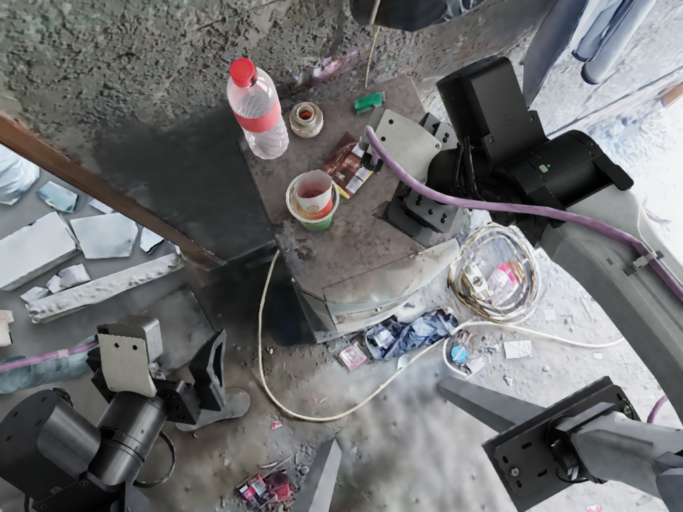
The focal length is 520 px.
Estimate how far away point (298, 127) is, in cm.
83.8
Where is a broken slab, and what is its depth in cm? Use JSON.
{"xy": [118, 244], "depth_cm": 200.1}
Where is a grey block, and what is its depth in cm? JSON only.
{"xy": [41, 247], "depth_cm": 195.8}
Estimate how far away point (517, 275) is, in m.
1.83
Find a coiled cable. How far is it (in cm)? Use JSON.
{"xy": [449, 285], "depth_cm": 181.2}
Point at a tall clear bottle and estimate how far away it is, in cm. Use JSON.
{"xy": [251, 111], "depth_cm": 67.5}
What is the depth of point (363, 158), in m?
0.52
